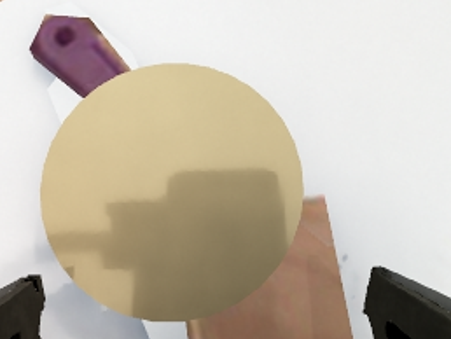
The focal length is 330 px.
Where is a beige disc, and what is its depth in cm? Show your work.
Location: (184, 140)
Endpoints: (40, 192), (304, 192)
Size in pixels = 304 - 40 = 264 px
Real size: about 9.9 cm
Distance = focal length * real size / size in pixels = 330 * 9.9 / 264 = 12.4 cm
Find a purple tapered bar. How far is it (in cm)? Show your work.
Location: (95, 62)
Endpoints: (50, 72), (101, 32)
Size in pixels = sqrt((101 - 50)^2 + (72 - 32)^2) = 65 px
Real size: about 3.2 cm
Distance = focal length * real size / size in pixels = 330 * 3.2 / 65 = 16.2 cm
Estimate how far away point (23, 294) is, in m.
0.082
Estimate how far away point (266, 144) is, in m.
0.130
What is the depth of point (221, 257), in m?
0.118
